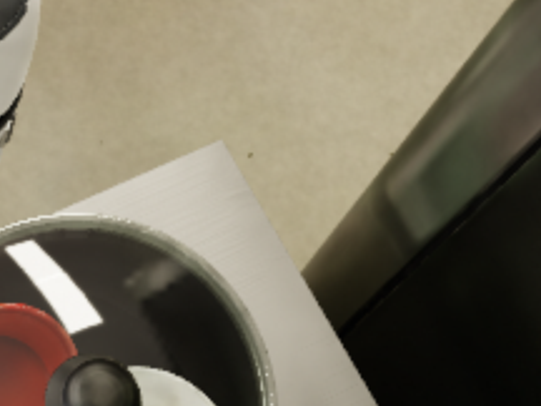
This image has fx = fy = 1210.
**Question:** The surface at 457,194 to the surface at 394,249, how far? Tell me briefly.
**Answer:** ~123 mm

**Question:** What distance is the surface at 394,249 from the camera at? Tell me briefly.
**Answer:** It's 993 mm away.

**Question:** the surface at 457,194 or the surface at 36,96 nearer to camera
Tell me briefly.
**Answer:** Pretty sure it's the surface at 457,194.

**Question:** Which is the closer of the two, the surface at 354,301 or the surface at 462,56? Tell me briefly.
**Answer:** The surface at 354,301, it seems.

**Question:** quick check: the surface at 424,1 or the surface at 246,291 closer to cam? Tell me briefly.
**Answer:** Going with the surface at 246,291.

